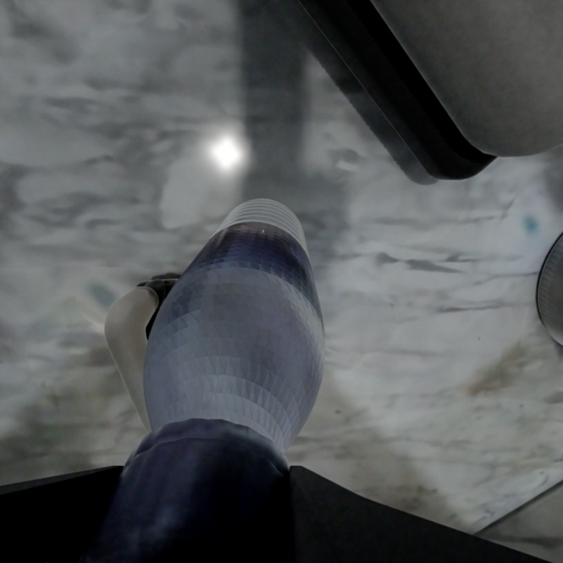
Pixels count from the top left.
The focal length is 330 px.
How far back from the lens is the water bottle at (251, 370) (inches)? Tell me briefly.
Approximately 3.0 inches.
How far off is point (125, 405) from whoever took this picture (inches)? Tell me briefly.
About 17.6 inches from the camera.
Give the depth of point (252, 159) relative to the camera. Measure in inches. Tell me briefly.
14.4 inches from the camera.
